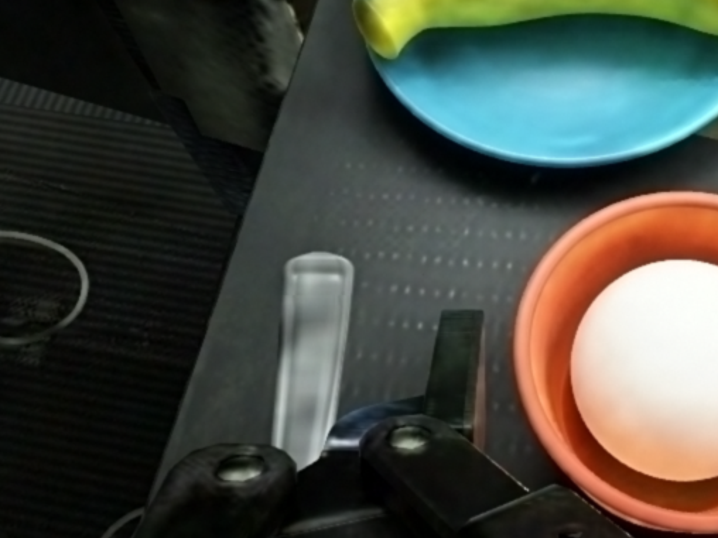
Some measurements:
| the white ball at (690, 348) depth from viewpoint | 15.3 cm. |
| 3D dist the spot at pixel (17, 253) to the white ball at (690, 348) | 106.9 cm. |
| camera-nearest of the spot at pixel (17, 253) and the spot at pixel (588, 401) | The spot at pixel (588, 401). |
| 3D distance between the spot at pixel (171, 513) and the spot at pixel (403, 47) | 15.2 cm. |
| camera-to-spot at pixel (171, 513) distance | 10.5 cm. |
